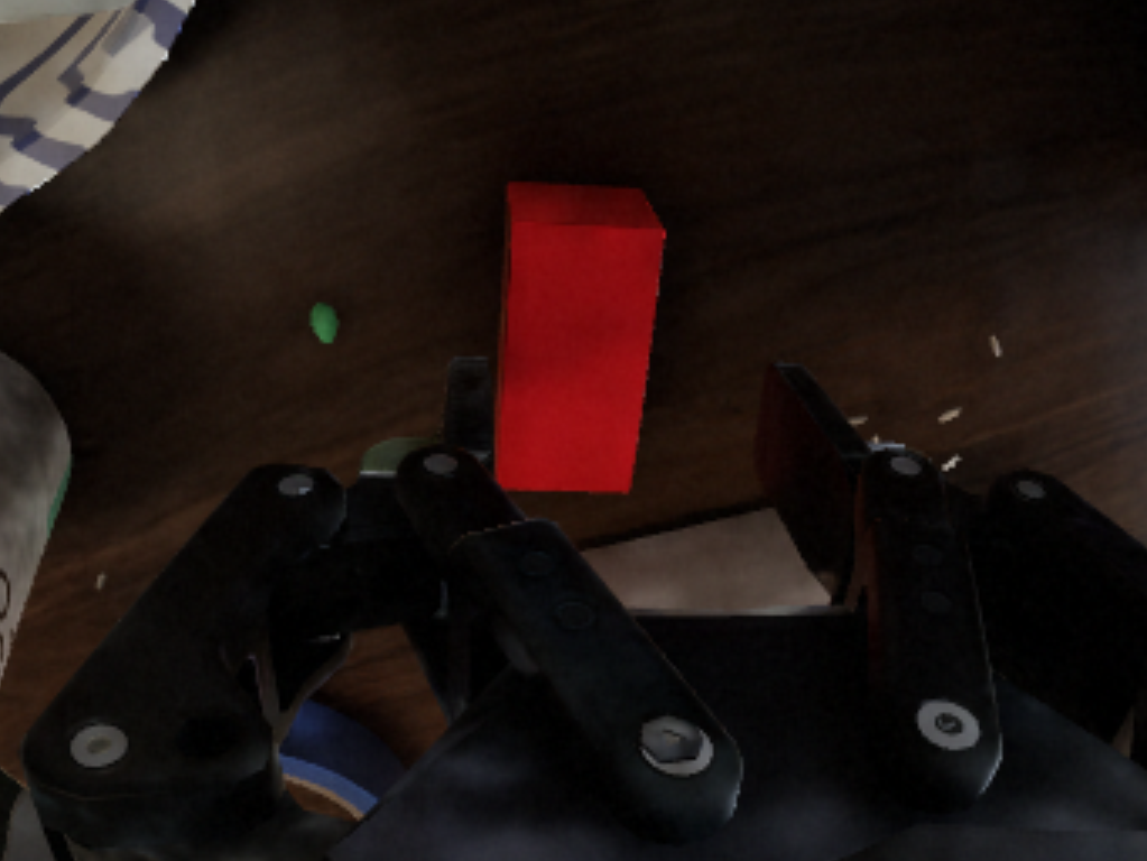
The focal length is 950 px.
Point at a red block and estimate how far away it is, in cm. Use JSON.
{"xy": [590, 311], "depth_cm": 18.0}
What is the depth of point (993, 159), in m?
0.19
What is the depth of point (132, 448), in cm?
22.8
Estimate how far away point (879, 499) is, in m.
0.12
